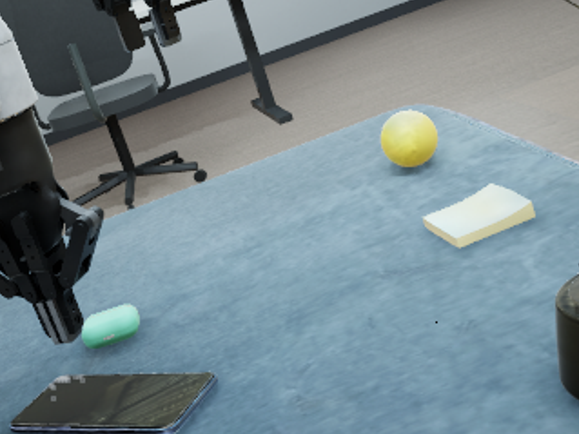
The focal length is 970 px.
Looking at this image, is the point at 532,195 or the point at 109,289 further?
the point at 109,289

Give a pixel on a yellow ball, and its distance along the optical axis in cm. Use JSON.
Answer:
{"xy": [412, 147], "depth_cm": 104.6}

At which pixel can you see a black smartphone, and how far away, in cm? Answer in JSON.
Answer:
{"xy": [100, 414], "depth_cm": 73.4}

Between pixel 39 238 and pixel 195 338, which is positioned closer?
pixel 39 238

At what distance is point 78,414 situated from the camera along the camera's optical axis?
2.440 ft

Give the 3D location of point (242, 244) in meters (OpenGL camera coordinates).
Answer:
(-0.050, -0.029, -1.020)

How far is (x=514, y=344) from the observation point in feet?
2.187

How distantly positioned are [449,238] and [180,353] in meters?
0.254

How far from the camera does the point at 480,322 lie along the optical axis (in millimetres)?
709

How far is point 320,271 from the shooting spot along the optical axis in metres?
0.887

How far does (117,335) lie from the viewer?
0.868m

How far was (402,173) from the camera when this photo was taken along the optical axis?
3.523 feet

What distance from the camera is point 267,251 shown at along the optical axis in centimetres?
97.7

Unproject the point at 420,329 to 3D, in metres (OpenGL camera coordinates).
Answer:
(0.097, -0.084, -0.726)

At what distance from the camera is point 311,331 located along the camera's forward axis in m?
0.779

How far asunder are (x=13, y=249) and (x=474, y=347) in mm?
334

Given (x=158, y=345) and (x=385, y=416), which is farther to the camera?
(x=158, y=345)

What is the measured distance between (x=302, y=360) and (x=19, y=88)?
289 mm

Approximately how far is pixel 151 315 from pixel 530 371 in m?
0.403
